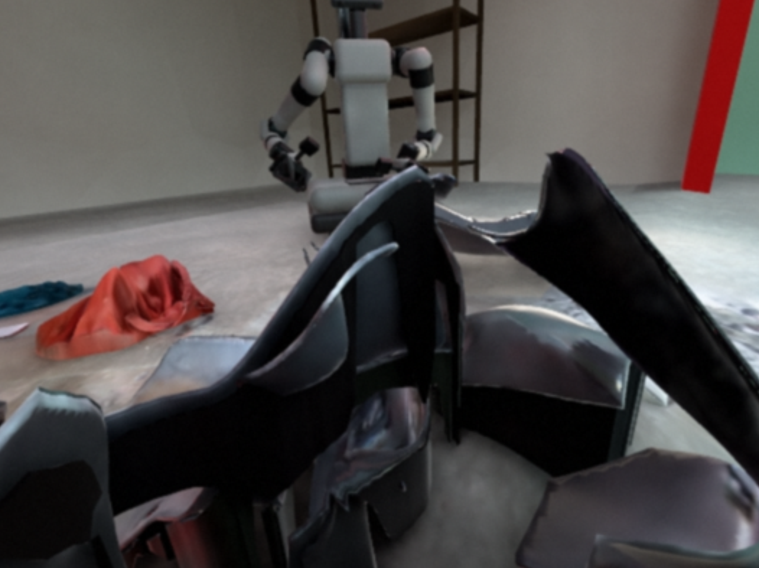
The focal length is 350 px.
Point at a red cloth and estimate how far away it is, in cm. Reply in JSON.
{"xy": [139, 294], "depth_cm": 64.0}
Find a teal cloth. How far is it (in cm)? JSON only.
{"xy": [5, 307], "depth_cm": 73.9}
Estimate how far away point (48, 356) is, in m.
0.57
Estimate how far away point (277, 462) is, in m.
0.19
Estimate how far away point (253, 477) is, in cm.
18.1
